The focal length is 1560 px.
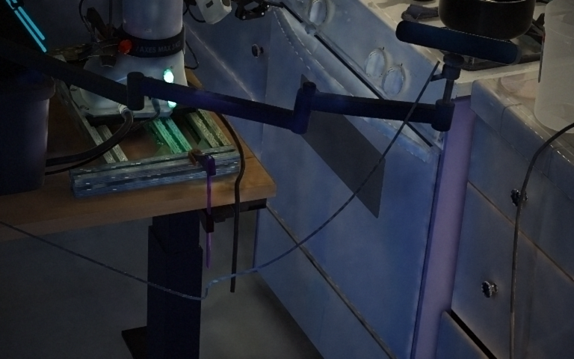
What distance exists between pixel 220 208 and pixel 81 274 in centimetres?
118.1

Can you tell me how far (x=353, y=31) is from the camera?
3.144m

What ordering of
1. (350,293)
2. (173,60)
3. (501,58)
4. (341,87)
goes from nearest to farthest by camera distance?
(501,58) → (173,60) → (341,87) → (350,293)

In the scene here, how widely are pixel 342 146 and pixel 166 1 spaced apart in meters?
0.621

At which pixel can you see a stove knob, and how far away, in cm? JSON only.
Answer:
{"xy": [373, 66], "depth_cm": 305.1}

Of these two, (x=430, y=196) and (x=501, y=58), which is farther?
(x=430, y=196)

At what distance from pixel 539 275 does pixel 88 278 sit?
142.1cm

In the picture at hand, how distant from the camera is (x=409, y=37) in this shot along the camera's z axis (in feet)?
7.060

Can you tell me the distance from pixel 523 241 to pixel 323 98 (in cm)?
76.8

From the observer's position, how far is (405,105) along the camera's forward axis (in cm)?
217.8

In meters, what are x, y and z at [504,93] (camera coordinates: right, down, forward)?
(0.392, -0.154, 2.812)

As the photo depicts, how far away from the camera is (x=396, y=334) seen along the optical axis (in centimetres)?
318.1

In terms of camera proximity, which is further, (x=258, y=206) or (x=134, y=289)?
(x=134, y=289)

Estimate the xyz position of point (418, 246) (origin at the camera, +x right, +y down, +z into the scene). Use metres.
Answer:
(0.255, 0.130, 3.038)

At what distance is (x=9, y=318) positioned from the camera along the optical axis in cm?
369.2

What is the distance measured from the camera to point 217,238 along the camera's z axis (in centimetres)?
402.7

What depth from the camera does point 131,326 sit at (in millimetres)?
3689

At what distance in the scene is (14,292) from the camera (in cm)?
378.0
